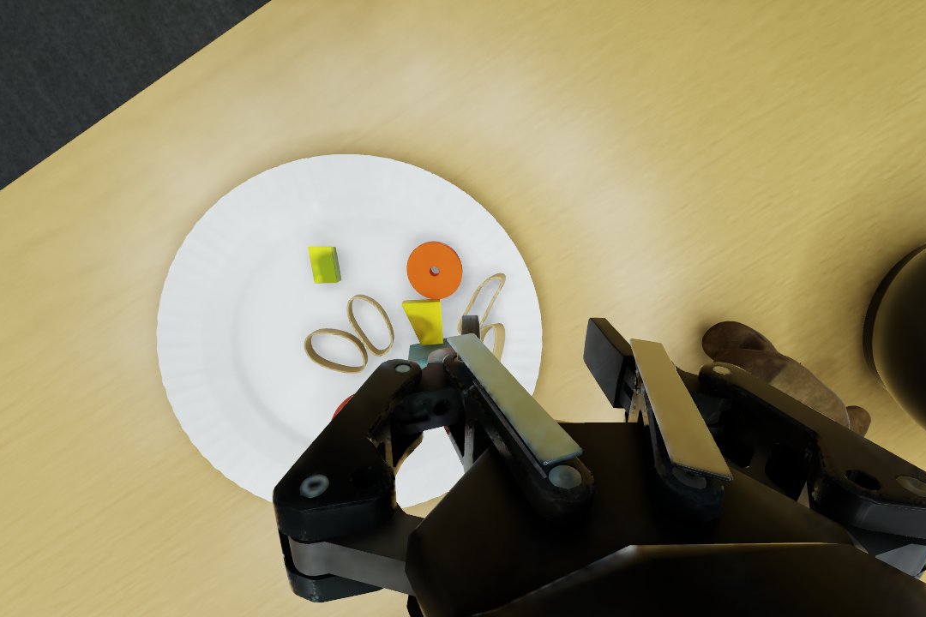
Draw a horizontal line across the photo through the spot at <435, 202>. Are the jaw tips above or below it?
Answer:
below
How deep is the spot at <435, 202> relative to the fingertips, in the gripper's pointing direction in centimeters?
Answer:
~8 cm
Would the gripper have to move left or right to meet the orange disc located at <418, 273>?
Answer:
left
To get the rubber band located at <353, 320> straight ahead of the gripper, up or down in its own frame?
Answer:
down
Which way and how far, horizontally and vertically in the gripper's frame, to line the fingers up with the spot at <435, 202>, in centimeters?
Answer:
left by 5 cm and up by 5 cm
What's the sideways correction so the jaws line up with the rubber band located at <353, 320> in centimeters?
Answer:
left by 10 cm
